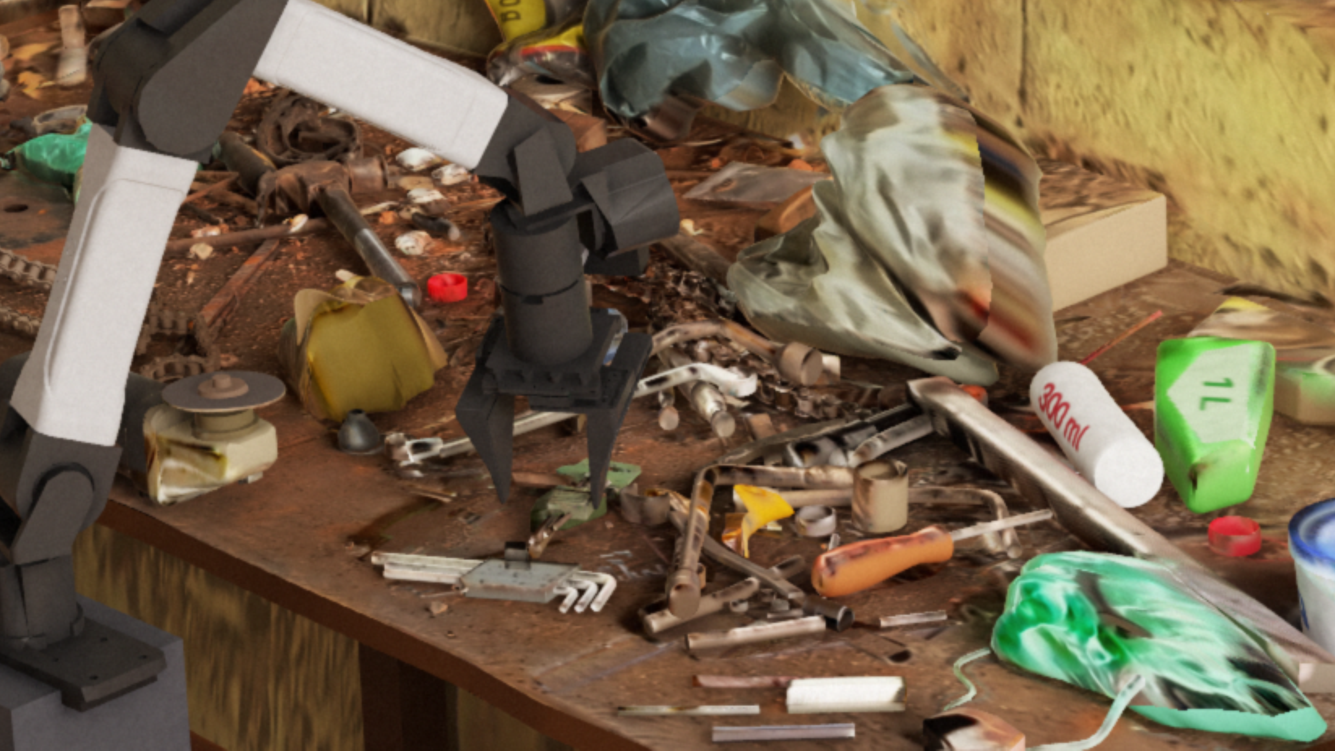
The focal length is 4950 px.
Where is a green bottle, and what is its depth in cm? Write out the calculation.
Position in the image: (1202, 401)
Opposite edges: (1154, 424), (1270, 424)
Size in pixels = 1270 - 1154 = 116 px
Actual size ≈ 8.2 cm
Depth = focal length × actual size / size in pixels = 4950 × 8.2 / 116 = 349.9 cm
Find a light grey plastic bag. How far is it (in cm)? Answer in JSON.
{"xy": [878, 266], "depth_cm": 356.7}
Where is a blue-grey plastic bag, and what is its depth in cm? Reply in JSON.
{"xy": [721, 31], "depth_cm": 396.4}
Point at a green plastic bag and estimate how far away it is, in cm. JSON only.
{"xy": [1231, 682], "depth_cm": 305.5}
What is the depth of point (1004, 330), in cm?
351.2
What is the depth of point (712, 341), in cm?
356.1
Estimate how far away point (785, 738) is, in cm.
305.0
